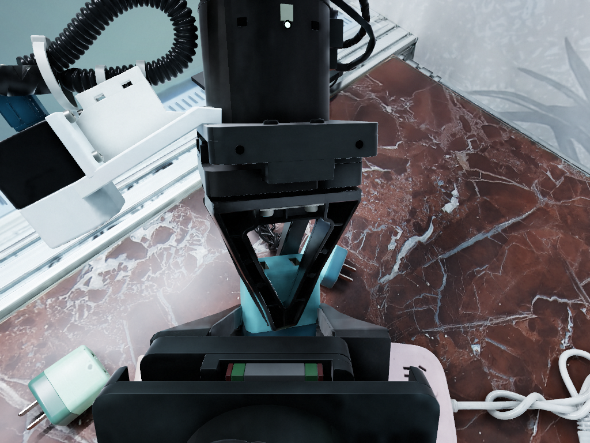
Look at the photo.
What distance is the knotted white cord at <568, 405> from the camera at?
(A) 0.337 metres (B) 0.737 metres (C) 0.154 metres (D) 1.610 metres
Answer: A
Does the spot at pixel <47, 300> or the spot at pixel <555, 255> sit farther from the camera?
(A) the spot at pixel <555, 255> (B) the spot at pixel <47, 300>
Answer: A
is the spot at pixel <368, 437> further away than 0.2 metres from cam
(A) Yes (B) No
Answer: B
At what distance from the camera does the spot at pixel <189, 442> appear?
(A) 0.038 metres (B) 0.106 metres (C) 0.054 metres (D) 0.076 metres
Answer: B
Estimate the camera's range to the spot at pixel <208, 422>.
(A) 0.205 metres (B) 0.107 metres
Answer: B
Could you check if the spot at pixel <413, 130> is closer to the camera than 0.2 metres?
(A) No (B) Yes
Answer: A
Say whether the spot at pixel <388, 145> is located less than 1.2 metres from the camera that shot this.
(A) Yes (B) No
Answer: A
